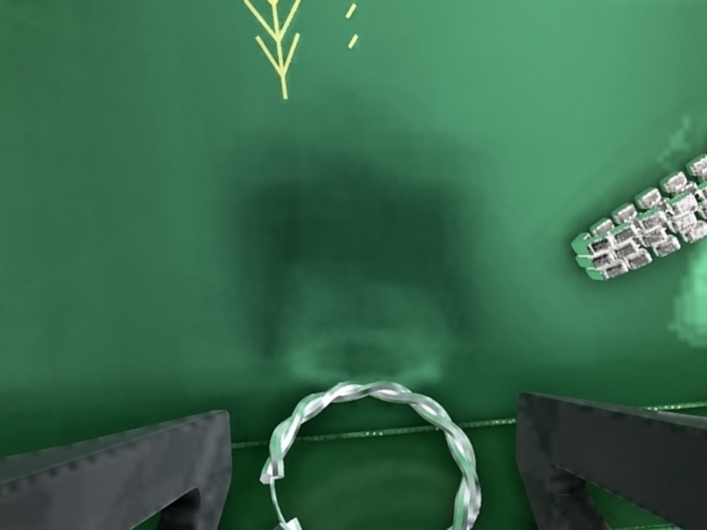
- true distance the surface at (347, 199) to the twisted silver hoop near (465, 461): 5.7 cm.
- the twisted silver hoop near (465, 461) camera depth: 8.1 cm.
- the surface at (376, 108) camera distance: 8.1 cm.
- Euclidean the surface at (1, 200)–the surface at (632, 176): 12.9 cm.
